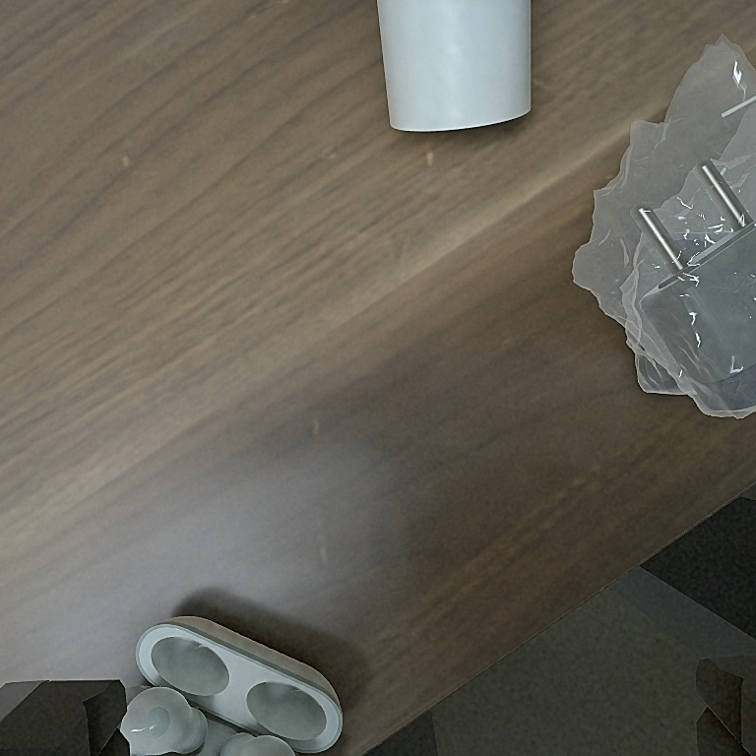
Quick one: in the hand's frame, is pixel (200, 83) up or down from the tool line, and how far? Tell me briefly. It's 0.132 m up.
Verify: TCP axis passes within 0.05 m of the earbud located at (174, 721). No
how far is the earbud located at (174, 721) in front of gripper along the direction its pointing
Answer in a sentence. Only counting the approach direction, the earbud located at (174, 721) is forward of the fingertip plane by 0.068 m.
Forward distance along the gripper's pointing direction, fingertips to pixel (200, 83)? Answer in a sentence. Counting only the direction the gripper points, pixel (200, 83) is ahead of the jaw tips by 0.113 m.
